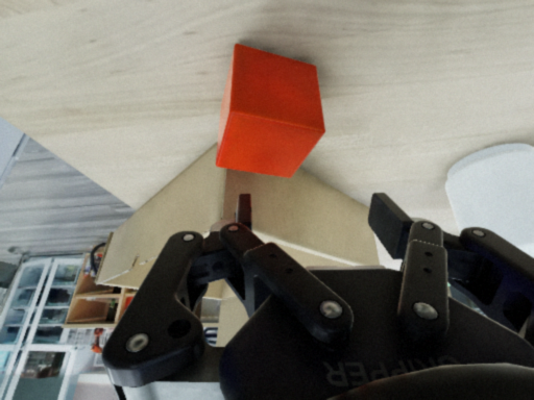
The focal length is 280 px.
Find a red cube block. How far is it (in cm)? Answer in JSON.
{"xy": [267, 107], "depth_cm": 13.9}
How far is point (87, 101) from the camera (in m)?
0.195
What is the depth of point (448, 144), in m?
0.237
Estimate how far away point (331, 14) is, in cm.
14.2
